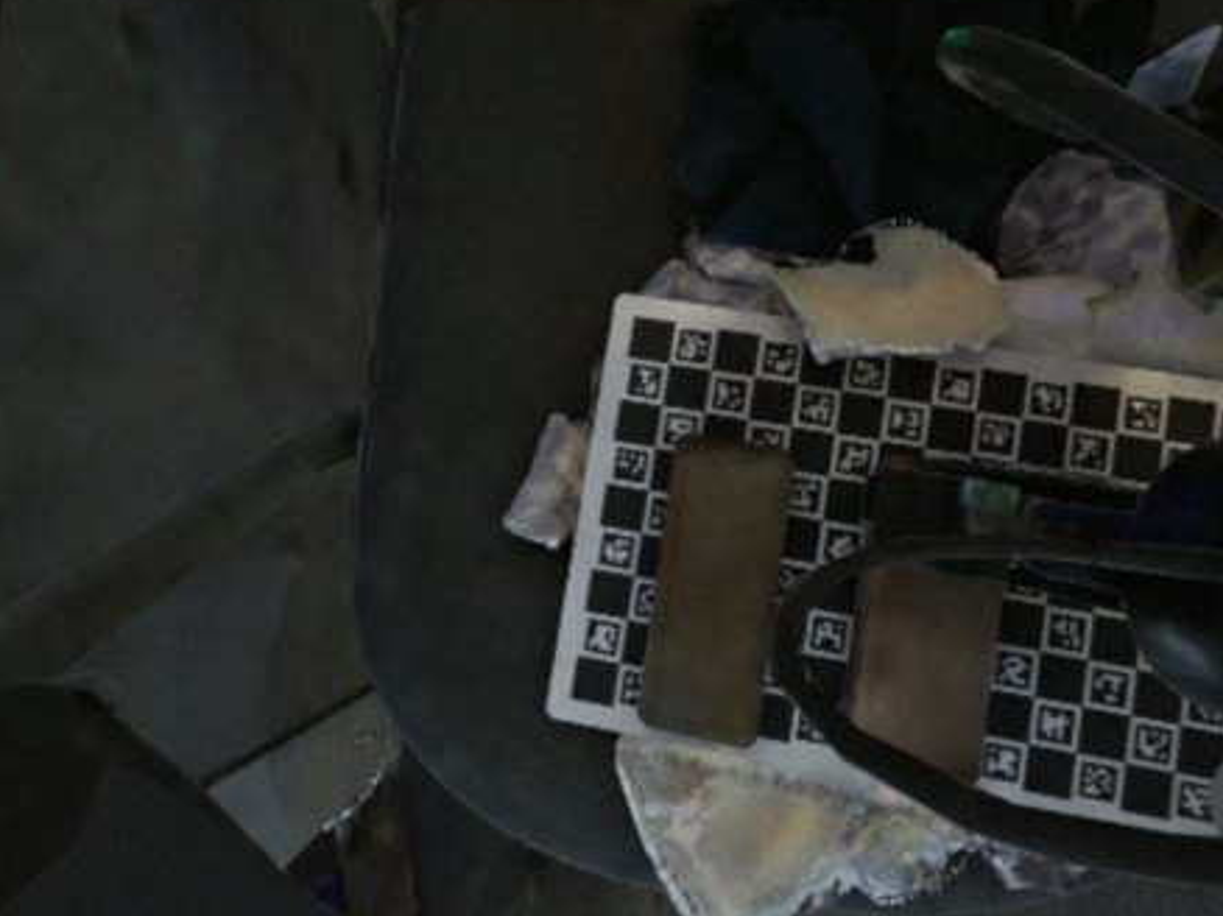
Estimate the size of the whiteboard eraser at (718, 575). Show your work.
Physical span ≈ 12.5 cm
Edge pixels: (694, 737), (738, 441)
Apparent span = sqrt((738 - 694)^2 + (737 - 441)^2) = 299 px
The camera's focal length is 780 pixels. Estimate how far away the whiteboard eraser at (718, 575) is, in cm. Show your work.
Distance from the camera = focal length * physical span / apparent span = 780 * 12.5 / 299 = 32.6 cm
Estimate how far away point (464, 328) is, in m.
0.398
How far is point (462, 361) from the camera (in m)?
0.395
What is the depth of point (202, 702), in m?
0.548
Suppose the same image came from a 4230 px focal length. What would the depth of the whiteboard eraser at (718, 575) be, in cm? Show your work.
Distance from the camera = focal length * physical span / apparent span = 4230 * 12.5 / 299 = 176.8 cm
